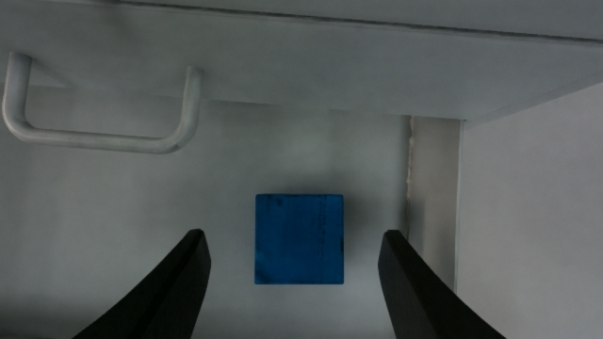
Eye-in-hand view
Quick one: depth of the blue block at pixel x=297, y=235? Reply in plain English.
Answer:
Measured from the camera, the blue block at pixel x=297, y=235 is 16.0 cm away.
Quick one: depth of the point at x=448, y=17? Reply in plain English.
Answer:
Measured from the camera, the point at x=448, y=17 is 6.5 cm away.
Quick one: depth of the point at x=95, y=253? Reply in plain English.
Answer:
Measured from the camera, the point at x=95, y=253 is 20.5 cm away.
Quick one: depth of the point at x=347, y=234? Reply in plain English.
Answer:
Measured from the camera, the point at x=347, y=234 is 20.8 cm away.
Quick one: depth of the point at x=36, y=282? Reply in plain English.
Answer:
Measured from the camera, the point at x=36, y=282 is 20.3 cm away.
